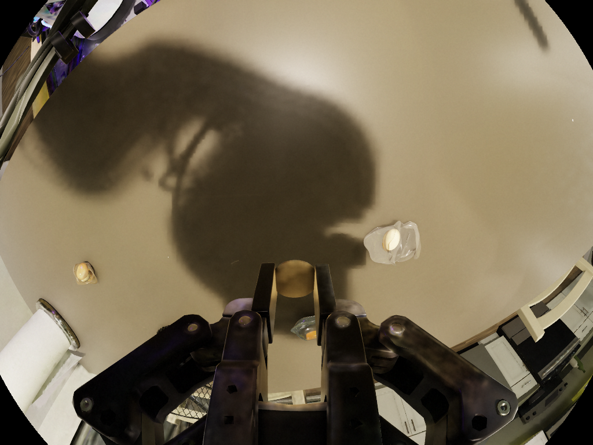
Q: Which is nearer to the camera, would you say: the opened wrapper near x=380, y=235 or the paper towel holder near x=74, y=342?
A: The opened wrapper, it seems.
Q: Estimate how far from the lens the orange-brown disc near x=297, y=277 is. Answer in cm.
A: Somewhere near 11.6 cm.
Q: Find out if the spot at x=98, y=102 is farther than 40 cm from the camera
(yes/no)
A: No.
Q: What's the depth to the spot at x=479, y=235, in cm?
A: It's about 24.3 cm away.
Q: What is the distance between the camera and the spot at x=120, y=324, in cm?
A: The camera is 31.0 cm from the spot at x=120, y=324.
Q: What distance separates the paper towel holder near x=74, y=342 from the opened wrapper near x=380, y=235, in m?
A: It comes to 0.752 m.
